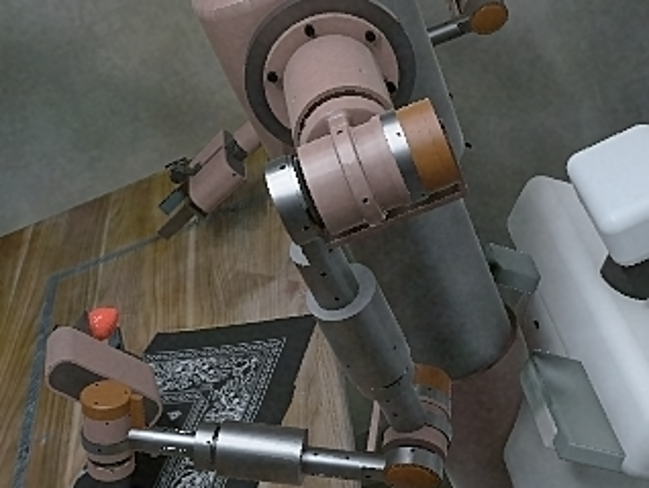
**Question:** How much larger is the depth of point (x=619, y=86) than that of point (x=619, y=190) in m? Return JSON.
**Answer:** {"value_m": 0.93}

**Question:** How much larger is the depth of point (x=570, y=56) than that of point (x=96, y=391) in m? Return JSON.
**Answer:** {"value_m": 0.99}

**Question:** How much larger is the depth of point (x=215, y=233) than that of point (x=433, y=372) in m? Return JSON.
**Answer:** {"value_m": 0.66}

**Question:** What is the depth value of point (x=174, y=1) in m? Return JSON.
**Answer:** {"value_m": 2.02}

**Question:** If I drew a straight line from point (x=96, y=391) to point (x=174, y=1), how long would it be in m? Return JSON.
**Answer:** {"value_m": 1.02}

